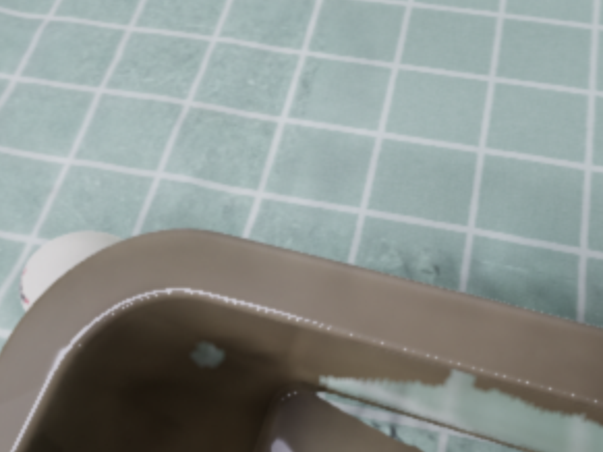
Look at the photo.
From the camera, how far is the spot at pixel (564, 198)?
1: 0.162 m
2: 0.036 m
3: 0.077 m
1: 0.162 m
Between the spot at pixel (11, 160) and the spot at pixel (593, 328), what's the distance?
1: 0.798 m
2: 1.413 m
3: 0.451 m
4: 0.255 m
4: 0.255 m
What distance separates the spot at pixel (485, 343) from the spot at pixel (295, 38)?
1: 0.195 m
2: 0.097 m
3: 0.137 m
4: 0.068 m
1: 0.195 m
